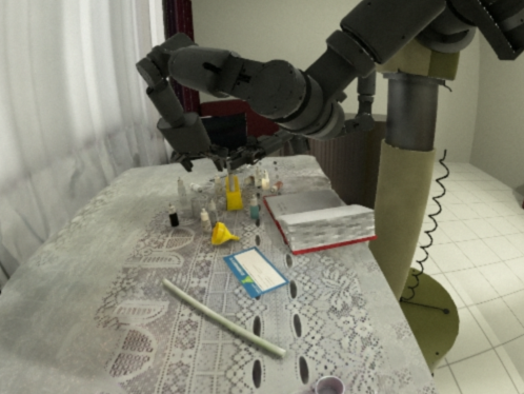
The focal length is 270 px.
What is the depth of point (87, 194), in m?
1.109
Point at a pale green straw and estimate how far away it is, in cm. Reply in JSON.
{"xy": [252, 336], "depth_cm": 38.2}
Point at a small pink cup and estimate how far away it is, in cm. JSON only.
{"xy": [336, 389], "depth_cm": 29.5}
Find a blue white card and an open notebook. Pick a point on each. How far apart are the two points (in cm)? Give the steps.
Blue white card: at (254, 272), depth ≈ 53.3 cm
Open notebook: at (323, 213), depth ≈ 62.8 cm
Offset across the image ≈ 20.0 cm
Depth offset = 62.8 − 53.3 = 9.5 cm
Total distance = √(offset across the image² + depth offset²) = √(20.0² + 9.5²) = 22.1 cm
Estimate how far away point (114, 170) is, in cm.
134.2
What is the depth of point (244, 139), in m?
1.358
